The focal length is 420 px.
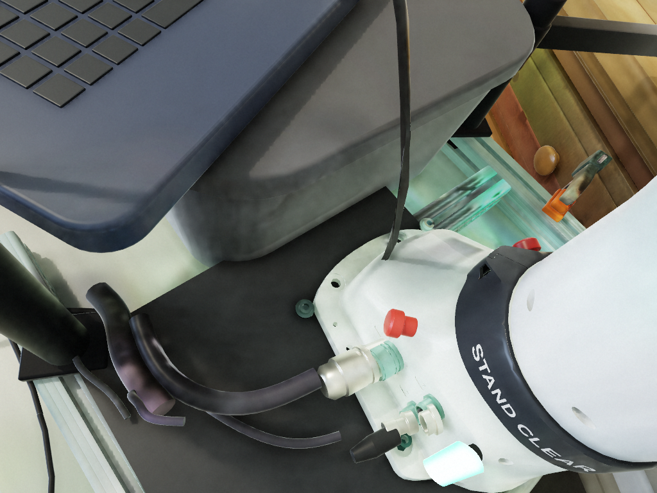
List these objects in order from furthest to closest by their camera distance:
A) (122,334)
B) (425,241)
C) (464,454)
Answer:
1. (425,241)
2. (122,334)
3. (464,454)

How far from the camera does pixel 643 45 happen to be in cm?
43.3

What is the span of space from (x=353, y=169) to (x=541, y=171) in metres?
0.481

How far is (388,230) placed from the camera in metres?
0.407

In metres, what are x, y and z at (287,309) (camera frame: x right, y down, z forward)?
(-0.034, 0.052, 0.350)

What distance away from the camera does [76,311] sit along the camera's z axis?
340 millimetres

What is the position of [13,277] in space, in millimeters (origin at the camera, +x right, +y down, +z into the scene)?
(-150, 15, 201)

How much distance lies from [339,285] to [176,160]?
0.205 m

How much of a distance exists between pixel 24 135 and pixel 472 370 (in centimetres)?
25.1

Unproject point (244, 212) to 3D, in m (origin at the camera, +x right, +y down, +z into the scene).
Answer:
(-0.056, -0.022, 0.279)

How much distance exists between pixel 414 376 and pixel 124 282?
264mm

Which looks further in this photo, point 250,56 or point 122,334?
point 122,334

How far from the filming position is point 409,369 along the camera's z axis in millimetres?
287

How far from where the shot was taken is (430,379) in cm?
26.7

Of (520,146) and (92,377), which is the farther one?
(520,146)

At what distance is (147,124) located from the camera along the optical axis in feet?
0.664

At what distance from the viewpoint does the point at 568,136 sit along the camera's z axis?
0.642m

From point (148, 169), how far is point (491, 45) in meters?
0.284

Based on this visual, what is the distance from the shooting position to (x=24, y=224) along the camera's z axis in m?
0.386

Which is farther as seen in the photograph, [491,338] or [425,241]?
[425,241]

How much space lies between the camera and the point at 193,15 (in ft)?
0.803

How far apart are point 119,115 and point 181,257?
0.216 metres

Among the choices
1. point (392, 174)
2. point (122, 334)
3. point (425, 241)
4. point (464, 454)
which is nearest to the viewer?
point (464, 454)
